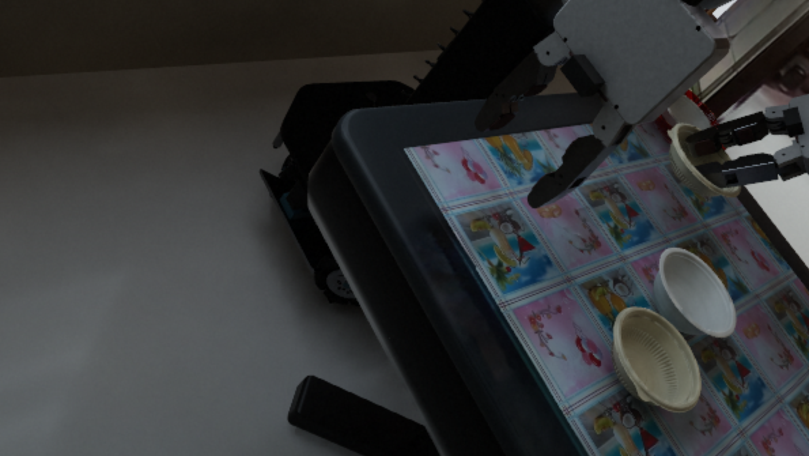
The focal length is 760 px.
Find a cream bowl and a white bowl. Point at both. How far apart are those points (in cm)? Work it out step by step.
Cream bowl: at (666, 368), depth ≈ 105.5 cm
White bowl: at (699, 300), depth ≈ 119.7 cm
Offset in the image plane ≈ 11.4 cm
Depth offset = 119.7 − 105.5 = 14.2 cm
Straight-line distance = √(offset in the image plane² + depth offset²) = √(11.4² + 14.2²) = 18.2 cm
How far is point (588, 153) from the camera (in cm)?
84.3
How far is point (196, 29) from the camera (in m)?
1.80
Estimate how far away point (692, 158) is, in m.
1.29
